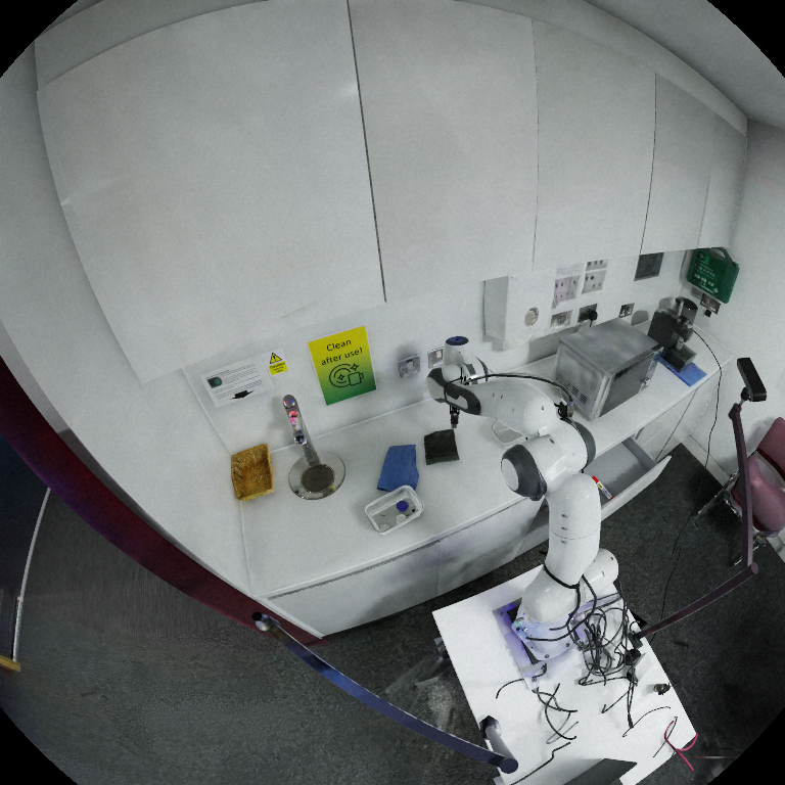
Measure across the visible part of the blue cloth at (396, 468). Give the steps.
True span ~ 12.3 cm
Edge pixels: (382, 468), (416, 468)
Span in the image = 416 - 382 = 34 px
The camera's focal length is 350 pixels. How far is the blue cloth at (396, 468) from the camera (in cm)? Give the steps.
Distance = focal length * true span / span in the image = 350 * 12.3 / 34 = 126.6 cm
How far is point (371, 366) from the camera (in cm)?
126.0
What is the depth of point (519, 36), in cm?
45.7
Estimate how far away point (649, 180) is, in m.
0.822
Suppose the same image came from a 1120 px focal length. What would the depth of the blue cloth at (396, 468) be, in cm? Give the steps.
Distance = focal length * true span / span in the image = 1120 * 12.3 / 34 = 405.2 cm
